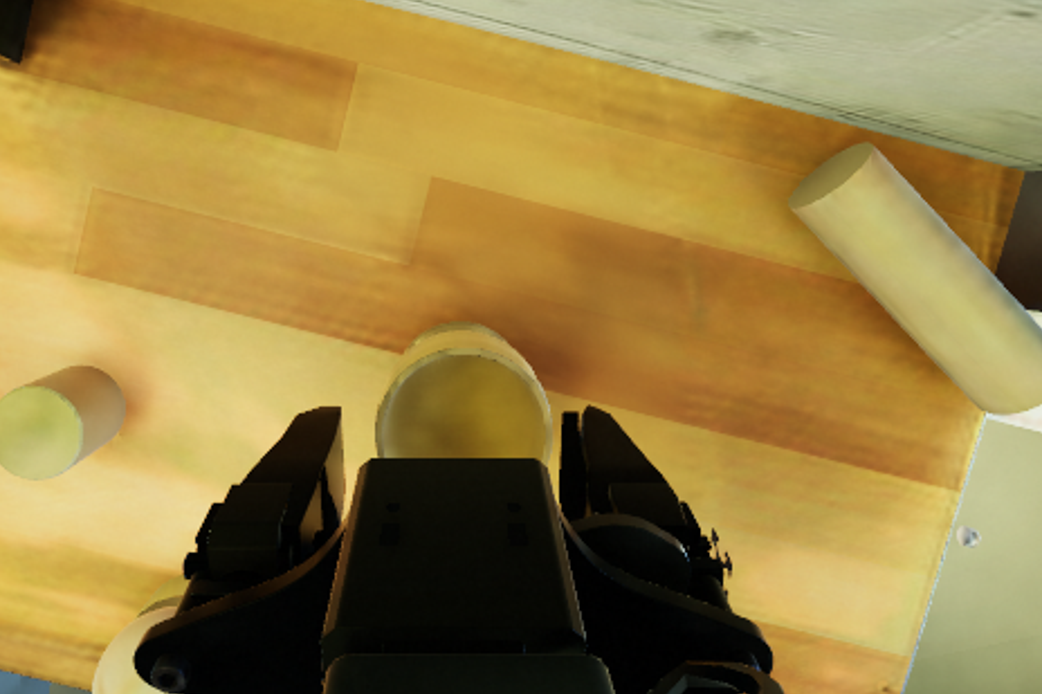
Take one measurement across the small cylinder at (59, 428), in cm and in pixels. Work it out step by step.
Real size ~ 2.7 cm
Opposite edges: (35, 379), (76, 462)
Size in the image = sqrt((76 - 35)**2 + (462 - 379)**2) = 93 px
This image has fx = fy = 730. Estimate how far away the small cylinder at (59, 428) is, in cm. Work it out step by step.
Depth = focal length * real size / size in the image = 730 * 2.7 / 93 = 21.2 cm
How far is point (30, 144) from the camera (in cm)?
23.8
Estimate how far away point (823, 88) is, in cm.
20.7
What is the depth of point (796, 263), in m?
0.242
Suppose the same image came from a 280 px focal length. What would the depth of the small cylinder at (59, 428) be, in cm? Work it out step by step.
Depth = focal length * real size / size in the image = 280 * 2.7 / 93 = 8.1 cm
